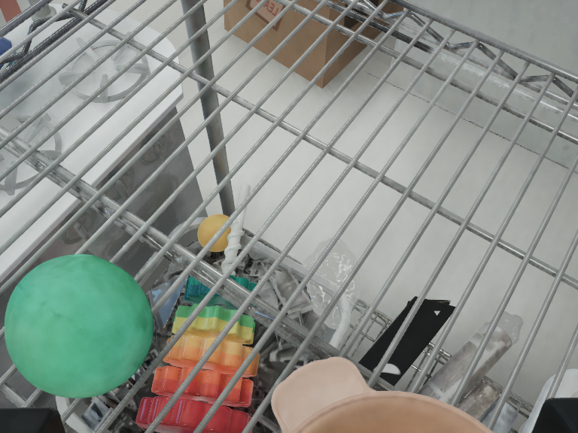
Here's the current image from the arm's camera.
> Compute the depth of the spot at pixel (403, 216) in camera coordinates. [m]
1.163
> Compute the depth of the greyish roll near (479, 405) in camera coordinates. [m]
0.776
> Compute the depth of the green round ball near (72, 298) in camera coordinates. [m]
0.232
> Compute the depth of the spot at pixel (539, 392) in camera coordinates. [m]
0.980
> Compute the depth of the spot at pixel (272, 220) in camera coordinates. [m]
0.324
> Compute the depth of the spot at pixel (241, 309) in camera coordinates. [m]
0.295
